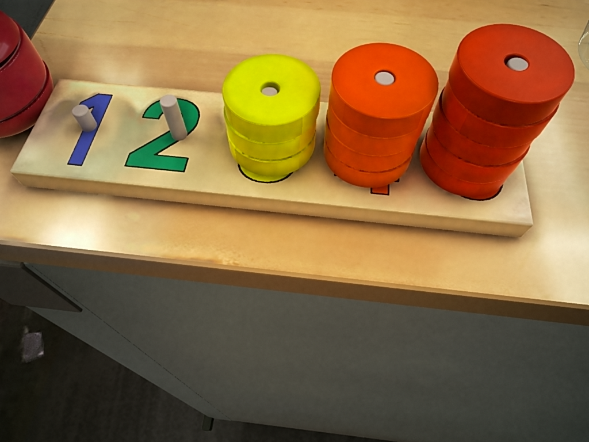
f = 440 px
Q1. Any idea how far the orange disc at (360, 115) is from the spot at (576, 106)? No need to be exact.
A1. 14 centimetres

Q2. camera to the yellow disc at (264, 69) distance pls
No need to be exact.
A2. 17 centimetres

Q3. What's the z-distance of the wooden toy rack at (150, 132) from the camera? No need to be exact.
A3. 19 centimetres

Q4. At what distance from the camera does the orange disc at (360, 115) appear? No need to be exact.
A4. 15 centimetres

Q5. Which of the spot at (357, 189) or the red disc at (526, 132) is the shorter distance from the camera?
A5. The red disc at (526, 132)

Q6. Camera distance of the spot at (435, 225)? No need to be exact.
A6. 18 centimetres

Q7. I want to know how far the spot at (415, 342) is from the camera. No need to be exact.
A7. 23 centimetres

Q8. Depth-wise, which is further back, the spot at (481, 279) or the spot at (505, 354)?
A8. The spot at (505, 354)

